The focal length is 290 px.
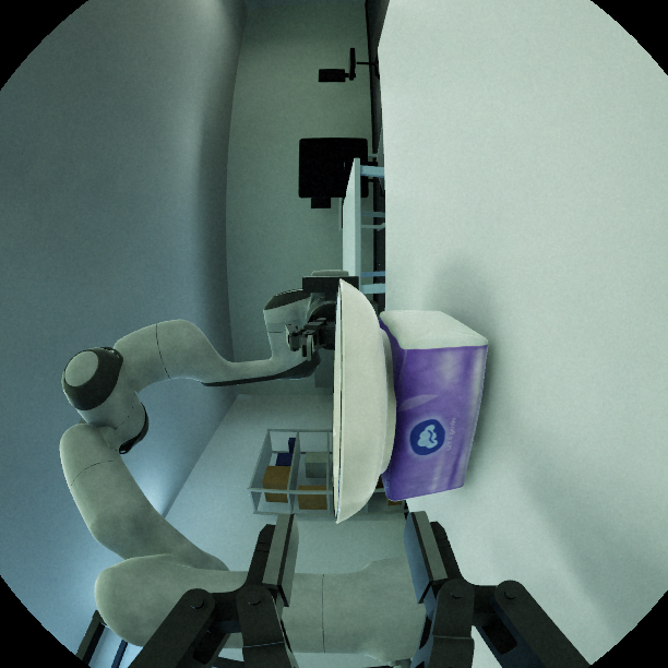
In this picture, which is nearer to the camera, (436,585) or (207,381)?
(436,585)

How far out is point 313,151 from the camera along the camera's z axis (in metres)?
1.621

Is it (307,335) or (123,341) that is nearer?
(307,335)

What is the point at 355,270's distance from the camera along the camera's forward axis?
3.835 feet

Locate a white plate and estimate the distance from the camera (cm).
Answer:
(357,464), 12.9 cm

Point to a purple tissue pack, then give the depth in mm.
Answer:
(439, 400), 159 mm

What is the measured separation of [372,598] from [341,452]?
236 millimetres

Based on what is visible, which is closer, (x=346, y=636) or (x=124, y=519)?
(x=346, y=636)

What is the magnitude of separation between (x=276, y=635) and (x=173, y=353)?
0.477 meters

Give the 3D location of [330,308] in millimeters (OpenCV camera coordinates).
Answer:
(-6, -39, 437)

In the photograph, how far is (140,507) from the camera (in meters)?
0.272

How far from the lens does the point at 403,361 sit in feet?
0.513

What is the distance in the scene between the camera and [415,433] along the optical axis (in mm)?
162

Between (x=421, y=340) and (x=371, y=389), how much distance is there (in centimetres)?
4.4

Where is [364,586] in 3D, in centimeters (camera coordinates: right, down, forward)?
(3.1, 27.1, 22.3)

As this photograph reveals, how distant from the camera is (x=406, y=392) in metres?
0.158

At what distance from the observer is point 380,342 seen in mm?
159

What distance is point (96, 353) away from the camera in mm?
337

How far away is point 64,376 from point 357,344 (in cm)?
45.1
